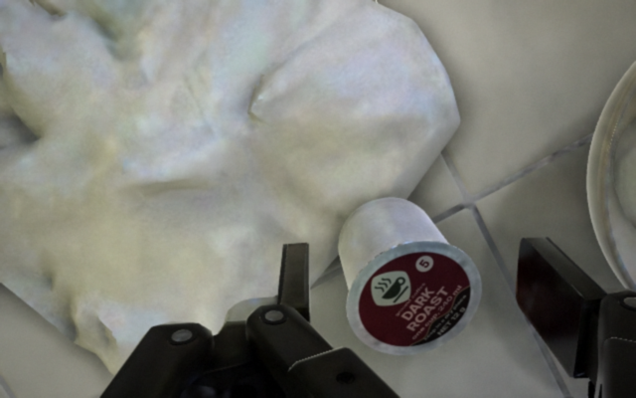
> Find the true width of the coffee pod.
5.9 cm
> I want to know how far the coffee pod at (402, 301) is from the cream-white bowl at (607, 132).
8.7 cm
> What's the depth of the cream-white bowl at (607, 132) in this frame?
18.1 cm
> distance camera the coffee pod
19.9 cm
